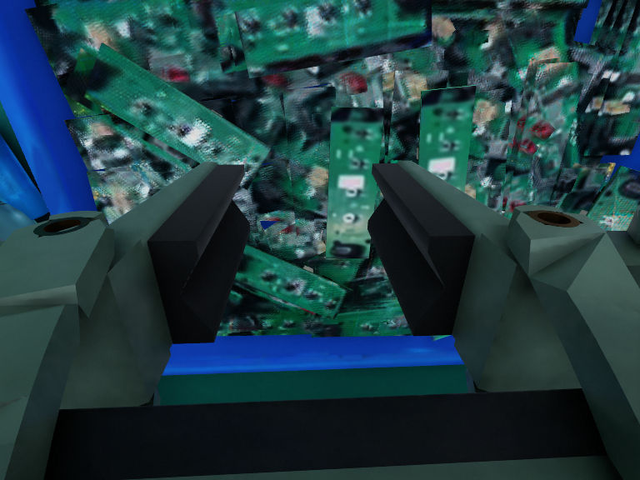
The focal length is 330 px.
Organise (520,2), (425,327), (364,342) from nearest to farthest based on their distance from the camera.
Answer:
(425,327) < (520,2) < (364,342)

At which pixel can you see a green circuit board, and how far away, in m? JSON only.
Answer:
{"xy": [356, 172], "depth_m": 0.174}

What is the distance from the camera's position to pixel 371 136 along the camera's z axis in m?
0.166

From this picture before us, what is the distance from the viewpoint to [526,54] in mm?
163

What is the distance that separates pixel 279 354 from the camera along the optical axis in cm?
22.8

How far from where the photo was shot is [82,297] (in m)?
0.032

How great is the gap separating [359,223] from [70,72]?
16.0 cm

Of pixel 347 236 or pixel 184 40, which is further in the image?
pixel 347 236

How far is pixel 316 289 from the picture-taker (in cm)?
20.7

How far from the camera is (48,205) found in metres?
0.170

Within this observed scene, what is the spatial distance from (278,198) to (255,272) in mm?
47

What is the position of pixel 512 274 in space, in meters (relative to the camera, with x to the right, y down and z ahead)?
(0.026, 0.005, 0.045)

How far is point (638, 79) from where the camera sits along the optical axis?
0.167 meters

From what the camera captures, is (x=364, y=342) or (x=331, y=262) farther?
(x=364, y=342)

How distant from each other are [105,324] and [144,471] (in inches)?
1.14

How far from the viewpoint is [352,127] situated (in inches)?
6.45

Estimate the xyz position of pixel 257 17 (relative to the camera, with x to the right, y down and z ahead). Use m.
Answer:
(-0.027, -0.095, 0.142)
